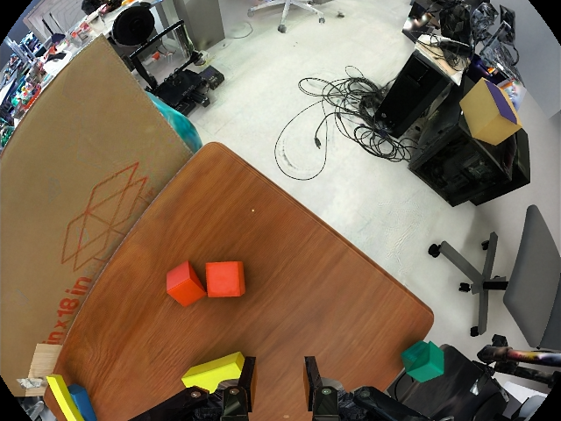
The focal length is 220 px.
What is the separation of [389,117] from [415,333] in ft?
3.627

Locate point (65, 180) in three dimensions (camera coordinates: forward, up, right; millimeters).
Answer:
(137, 28, -198)

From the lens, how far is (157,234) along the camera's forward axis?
0.214 m

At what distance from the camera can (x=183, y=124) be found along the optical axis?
0.769 feet

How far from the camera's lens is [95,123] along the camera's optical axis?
137 mm

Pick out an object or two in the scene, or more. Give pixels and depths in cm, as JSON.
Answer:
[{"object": "tan box", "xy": [492, 124], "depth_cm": 50.7}, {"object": "black computer", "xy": [433, 67], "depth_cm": 61.2}, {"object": "white chair", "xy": [285, 12], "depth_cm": 125.7}]

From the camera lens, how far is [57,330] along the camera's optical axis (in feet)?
0.572

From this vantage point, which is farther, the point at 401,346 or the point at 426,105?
the point at 426,105

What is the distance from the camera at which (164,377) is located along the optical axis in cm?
17.5

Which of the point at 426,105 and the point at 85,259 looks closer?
the point at 85,259

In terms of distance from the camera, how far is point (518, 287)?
0.439 metres

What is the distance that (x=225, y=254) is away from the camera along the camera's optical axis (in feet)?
0.692

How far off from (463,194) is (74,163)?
1366 mm

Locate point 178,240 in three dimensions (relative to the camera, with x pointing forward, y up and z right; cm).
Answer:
(21.3, -3.1, -10.5)

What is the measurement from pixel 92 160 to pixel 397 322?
34.4cm

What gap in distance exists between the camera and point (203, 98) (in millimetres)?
1063

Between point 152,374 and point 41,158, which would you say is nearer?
point 41,158

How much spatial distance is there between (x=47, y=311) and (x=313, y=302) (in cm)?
34.2
